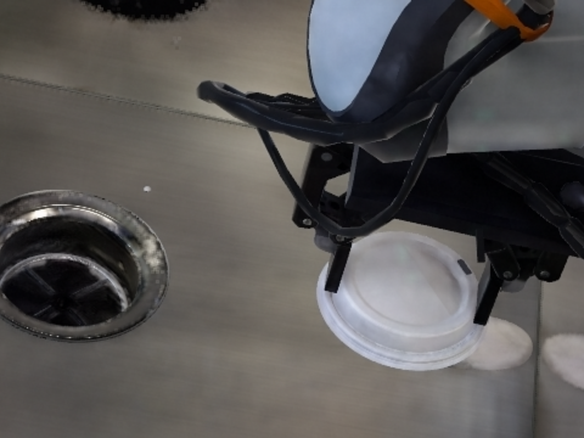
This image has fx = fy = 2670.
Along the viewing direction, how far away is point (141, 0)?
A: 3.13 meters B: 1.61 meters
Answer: B
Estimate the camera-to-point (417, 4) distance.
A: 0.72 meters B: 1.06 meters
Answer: B
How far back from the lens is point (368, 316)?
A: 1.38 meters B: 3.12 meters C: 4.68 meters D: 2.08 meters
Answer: A
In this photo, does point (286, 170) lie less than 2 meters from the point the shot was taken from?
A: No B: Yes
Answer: B
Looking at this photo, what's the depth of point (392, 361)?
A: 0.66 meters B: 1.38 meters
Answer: B
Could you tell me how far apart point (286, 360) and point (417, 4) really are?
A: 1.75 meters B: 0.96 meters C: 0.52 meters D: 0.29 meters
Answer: C
